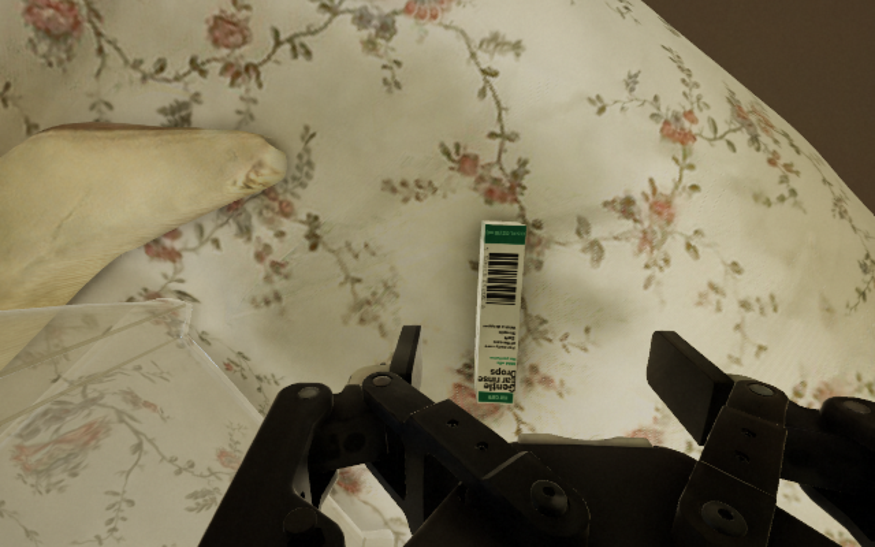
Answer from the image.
### How far is the small white box located at <495, 358> from my fingertips? [millimeters] Just the number.
64

### Estimate how much forward motion is left before the fingertips come level with the surface at <863, 339>. [millimeters] Just the number.
90

### If the end effector should aim straight at the surface at <696, 131>, what in-plane move is needed? [millimeters]
right by 114 / up by 84

